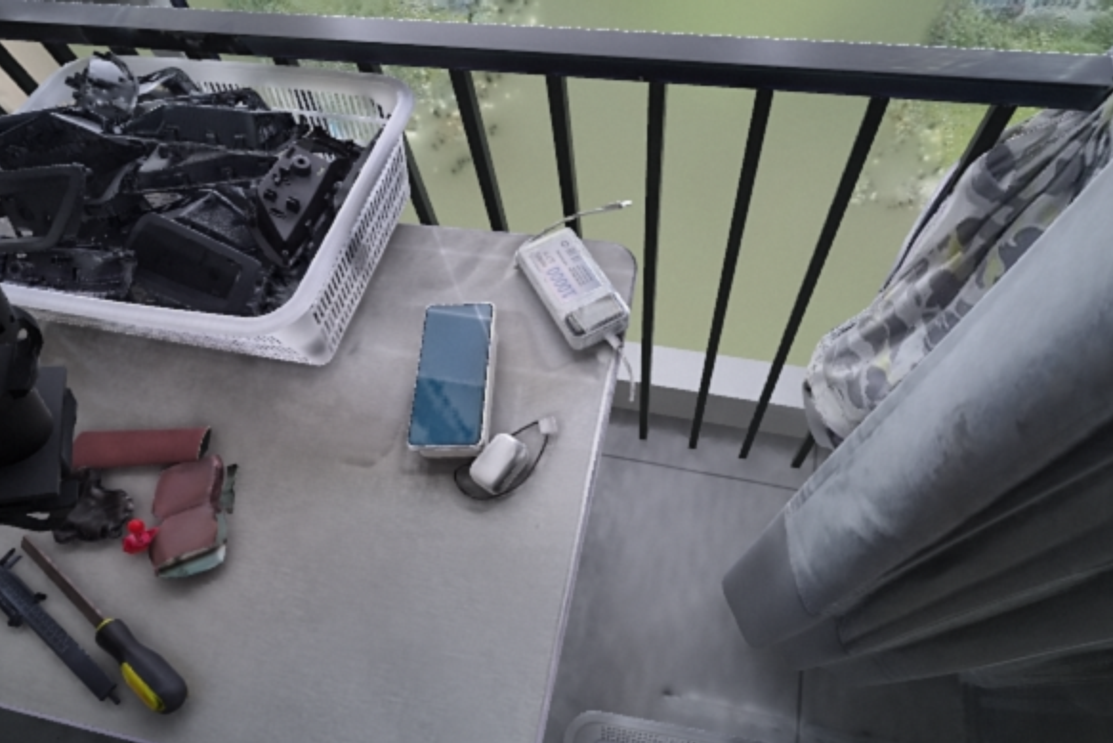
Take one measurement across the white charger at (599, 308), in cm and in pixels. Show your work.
Physical span ≈ 7.4 cm
Edge pixels: (563, 332), (619, 296)
Apparent span = √((619 − 563)² + (332 − 296)²) = 67 px
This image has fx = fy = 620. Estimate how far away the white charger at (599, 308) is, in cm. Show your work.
Distance = focal length × physical span ÷ apparent span = 620 × 7.4 ÷ 67 = 68.5 cm
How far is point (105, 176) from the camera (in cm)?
71.2
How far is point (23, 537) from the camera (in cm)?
61.5
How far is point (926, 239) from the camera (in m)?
0.730
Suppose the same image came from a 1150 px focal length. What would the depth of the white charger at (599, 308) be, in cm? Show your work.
Distance = focal length × physical span ÷ apparent span = 1150 × 7.4 ÷ 67 = 127.0 cm
